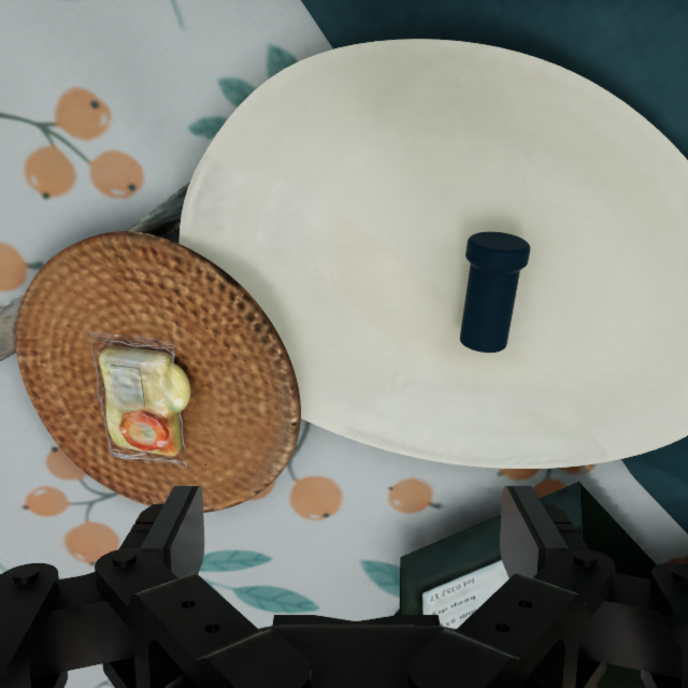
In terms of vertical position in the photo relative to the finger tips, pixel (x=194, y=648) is further down.
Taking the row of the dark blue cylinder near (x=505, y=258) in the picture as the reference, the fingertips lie below it.
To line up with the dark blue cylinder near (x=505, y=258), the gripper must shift right.
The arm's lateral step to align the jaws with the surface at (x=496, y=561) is 70 millimetres to the right.
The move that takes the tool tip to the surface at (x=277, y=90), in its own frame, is 28 millimetres to the left, 121 millimetres up and 110 millimetres forward.
